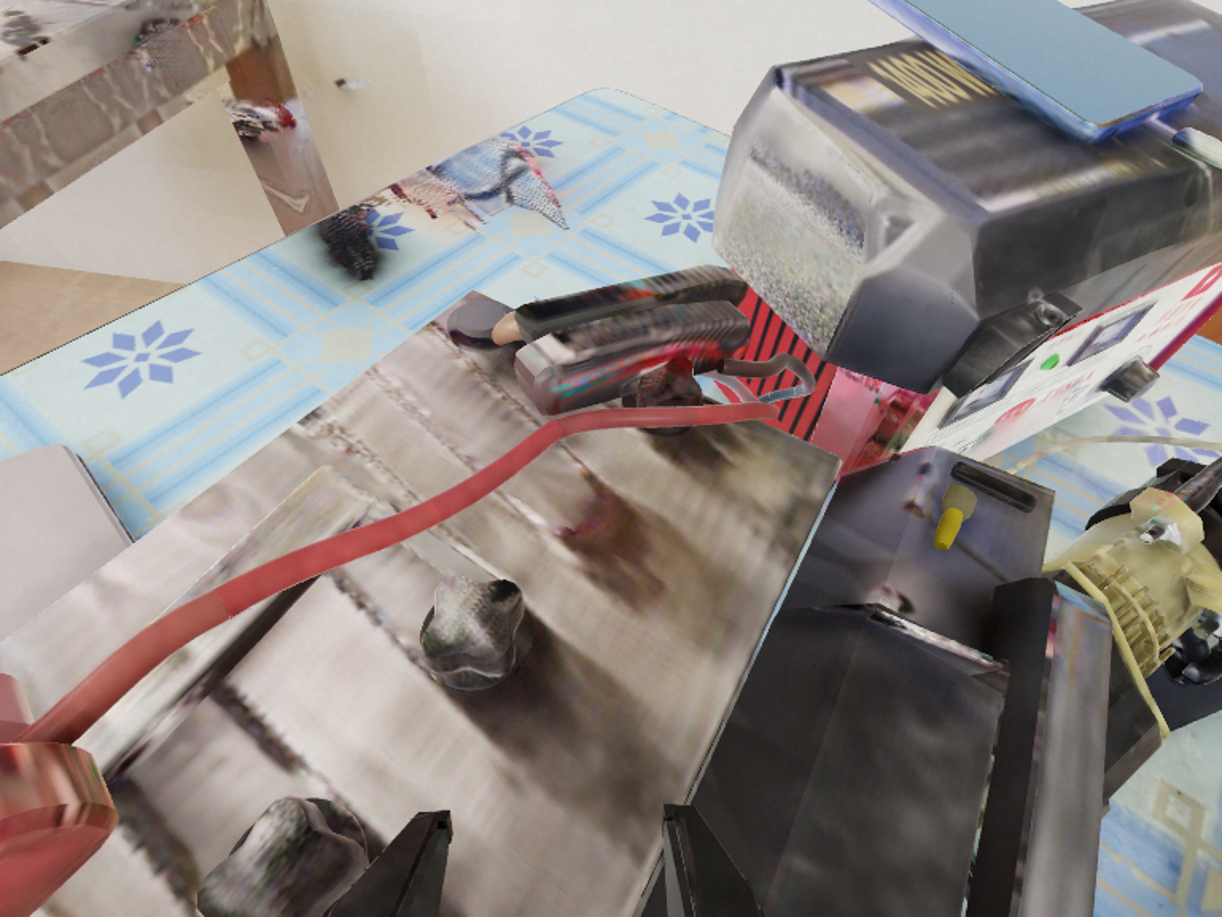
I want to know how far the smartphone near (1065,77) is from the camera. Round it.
About 26 centimetres
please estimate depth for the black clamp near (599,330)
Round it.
About 15 centimetres
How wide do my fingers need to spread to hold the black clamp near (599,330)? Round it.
About 3 centimetres
